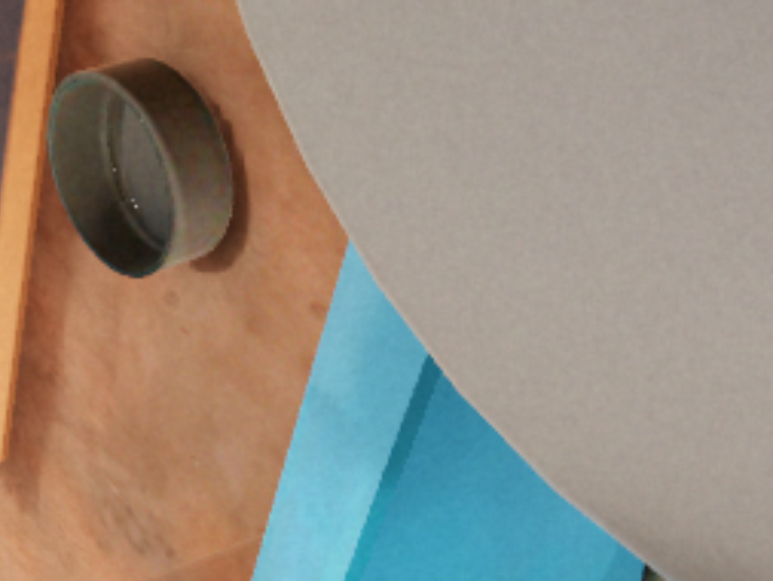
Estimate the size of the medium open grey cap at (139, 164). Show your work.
Real span ≈ 9.0 cm
Endpoints: (107, 64), (173, 265)
Apparent span = √((173 - 107)² + (265 - 64)²) = 212 px
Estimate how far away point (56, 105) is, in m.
0.622
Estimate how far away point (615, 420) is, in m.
0.085
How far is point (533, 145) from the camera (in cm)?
8.1
